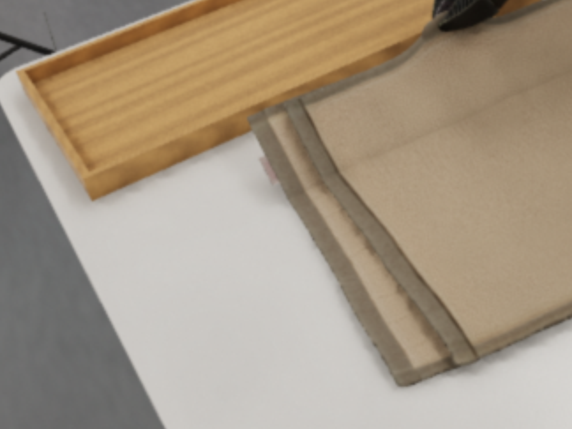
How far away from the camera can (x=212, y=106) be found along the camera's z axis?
1.062 metres

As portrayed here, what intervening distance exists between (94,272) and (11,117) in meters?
0.315

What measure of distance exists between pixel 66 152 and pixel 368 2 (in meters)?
0.370

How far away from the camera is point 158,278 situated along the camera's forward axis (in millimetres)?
881

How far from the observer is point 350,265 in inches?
32.78

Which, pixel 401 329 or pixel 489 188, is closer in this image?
pixel 401 329

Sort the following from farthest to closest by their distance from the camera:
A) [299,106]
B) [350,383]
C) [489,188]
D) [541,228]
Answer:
[299,106] → [489,188] → [541,228] → [350,383]

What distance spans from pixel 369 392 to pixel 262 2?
616 millimetres

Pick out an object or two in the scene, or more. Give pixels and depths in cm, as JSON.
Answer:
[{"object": "folded tan cloth", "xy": [500, 203], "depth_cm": 84.5}]

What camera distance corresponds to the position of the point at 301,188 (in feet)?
3.022

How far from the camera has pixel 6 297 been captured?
2235 millimetres

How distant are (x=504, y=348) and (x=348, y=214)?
0.198 metres

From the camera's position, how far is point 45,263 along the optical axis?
90.32 inches

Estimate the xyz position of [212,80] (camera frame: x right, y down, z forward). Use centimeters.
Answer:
(-7.4, -13.7, 110.5)

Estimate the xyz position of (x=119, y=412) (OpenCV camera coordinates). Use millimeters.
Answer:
(-285, 338, 1908)

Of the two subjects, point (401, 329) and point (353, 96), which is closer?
point (401, 329)

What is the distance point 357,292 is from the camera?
805 millimetres

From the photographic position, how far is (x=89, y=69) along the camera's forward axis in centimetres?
118.2
